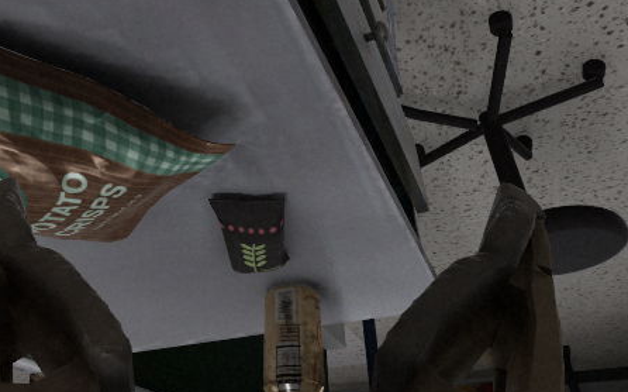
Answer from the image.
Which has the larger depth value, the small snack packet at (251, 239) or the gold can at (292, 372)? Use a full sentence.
Of the small snack packet at (251, 239) and the gold can at (292, 372), the one farther from the camera is the gold can.
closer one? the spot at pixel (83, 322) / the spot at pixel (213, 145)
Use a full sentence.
Comparing the spot at pixel (83, 322) and the spot at pixel (213, 145), the smaller distance from the camera belongs to the spot at pixel (83, 322).
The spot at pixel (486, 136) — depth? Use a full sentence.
The distance between the lens and the spot at pixel (486, 136) is 58.3 inches.
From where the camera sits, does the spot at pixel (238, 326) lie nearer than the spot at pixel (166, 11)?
no
